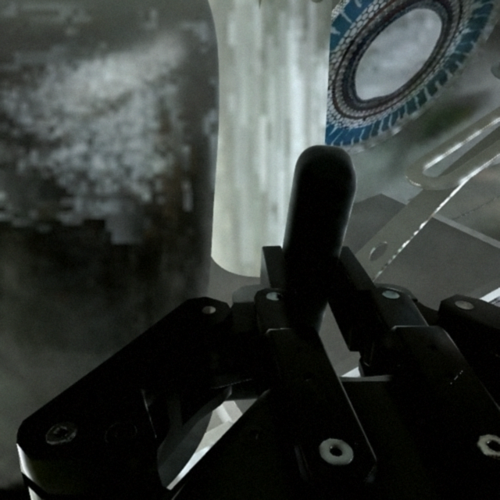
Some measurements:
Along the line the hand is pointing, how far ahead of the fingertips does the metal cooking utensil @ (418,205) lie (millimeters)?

98 millimeters

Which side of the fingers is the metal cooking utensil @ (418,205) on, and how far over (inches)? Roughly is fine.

3 inches to the right

